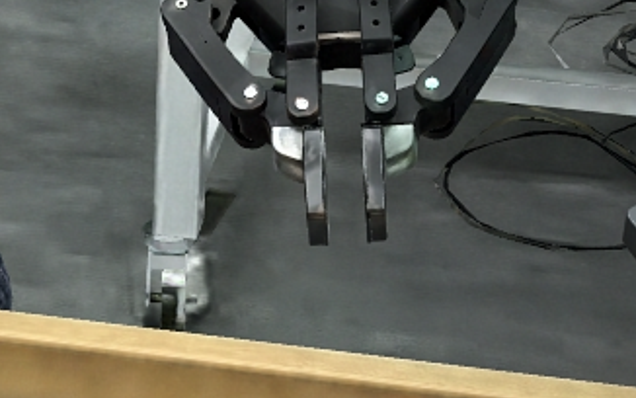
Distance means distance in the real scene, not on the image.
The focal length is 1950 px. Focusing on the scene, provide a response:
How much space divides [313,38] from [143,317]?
170.5 centimetres

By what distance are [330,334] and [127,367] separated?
1708 mm

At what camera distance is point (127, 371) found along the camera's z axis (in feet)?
2.18

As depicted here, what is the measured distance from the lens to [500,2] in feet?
2.31

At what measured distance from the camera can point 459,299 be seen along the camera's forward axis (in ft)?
8.10

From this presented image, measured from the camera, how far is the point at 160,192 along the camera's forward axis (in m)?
2.30

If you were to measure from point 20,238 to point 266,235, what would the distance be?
0.32 m

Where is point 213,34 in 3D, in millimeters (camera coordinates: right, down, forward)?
(-38, -59, 703)

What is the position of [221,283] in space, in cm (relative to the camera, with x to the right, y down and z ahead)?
(-12.2, 10.7, 246.3)

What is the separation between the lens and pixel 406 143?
682 millimetres

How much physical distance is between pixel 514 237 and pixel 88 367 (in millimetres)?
1986

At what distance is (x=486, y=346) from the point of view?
2.37 meters

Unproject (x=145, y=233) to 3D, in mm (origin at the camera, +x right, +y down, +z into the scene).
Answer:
(-207, 41, 2332)

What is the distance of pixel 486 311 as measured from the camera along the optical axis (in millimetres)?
2445

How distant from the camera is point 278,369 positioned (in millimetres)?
659

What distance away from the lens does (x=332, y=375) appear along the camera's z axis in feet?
2.16

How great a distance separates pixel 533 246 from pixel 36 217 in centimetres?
66.5
